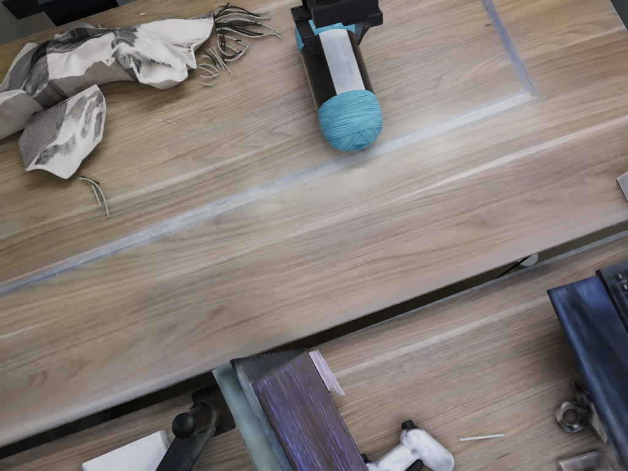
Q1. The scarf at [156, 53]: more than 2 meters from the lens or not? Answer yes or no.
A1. No

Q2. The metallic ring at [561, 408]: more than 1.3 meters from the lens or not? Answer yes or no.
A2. No

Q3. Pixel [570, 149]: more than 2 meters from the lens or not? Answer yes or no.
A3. No

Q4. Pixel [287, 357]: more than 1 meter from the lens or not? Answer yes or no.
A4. No

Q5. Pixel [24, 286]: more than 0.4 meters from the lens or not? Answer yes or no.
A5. Yes

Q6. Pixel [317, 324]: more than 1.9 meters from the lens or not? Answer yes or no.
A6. No

